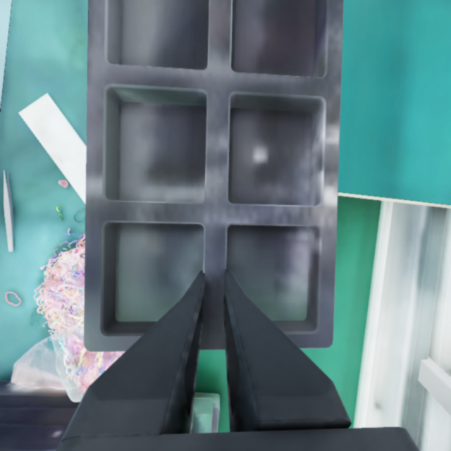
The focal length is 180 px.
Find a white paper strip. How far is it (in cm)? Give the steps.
Location: (60, 146)
Endpoints: (51, 158), (79, 137)
Size in pixels = sqrt((79 - 51)^2 + (158 - 137)^2) = 35 px
Actual size ≈ 6.0 cm
Distance from the camera = focal length * actual size / size in pixels = 180 * 6.0 / 35 = 30.9 cm
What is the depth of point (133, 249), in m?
0.117
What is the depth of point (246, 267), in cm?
12.1
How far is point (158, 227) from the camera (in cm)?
11.7
